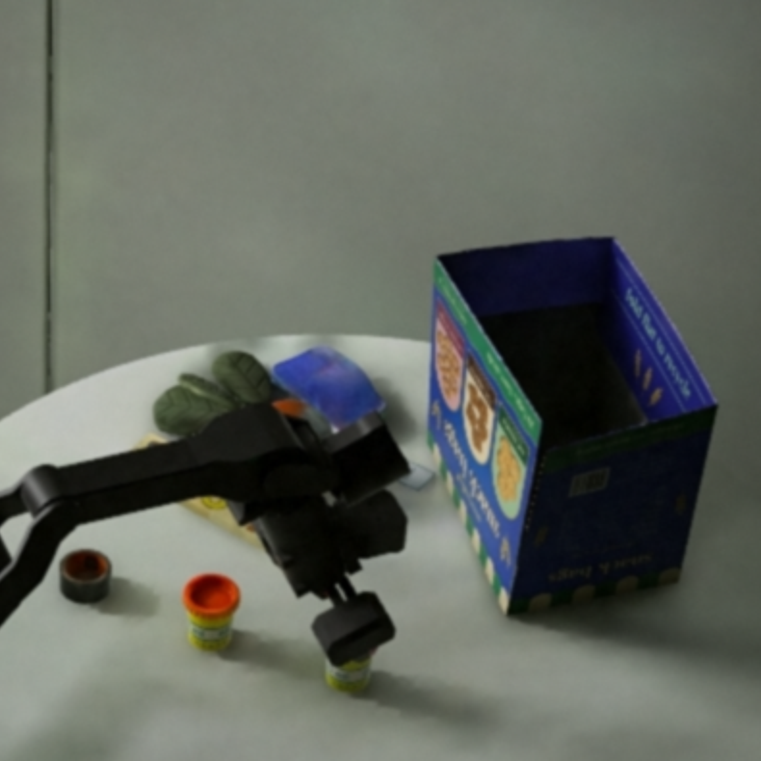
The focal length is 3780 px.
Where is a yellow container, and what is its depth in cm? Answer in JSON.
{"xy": [205, 632], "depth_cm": 334.7}
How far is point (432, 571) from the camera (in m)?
3.463
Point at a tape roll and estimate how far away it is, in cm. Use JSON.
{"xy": [93, 557], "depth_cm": 341.1}
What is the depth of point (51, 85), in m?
3.987
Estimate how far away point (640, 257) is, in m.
3.849
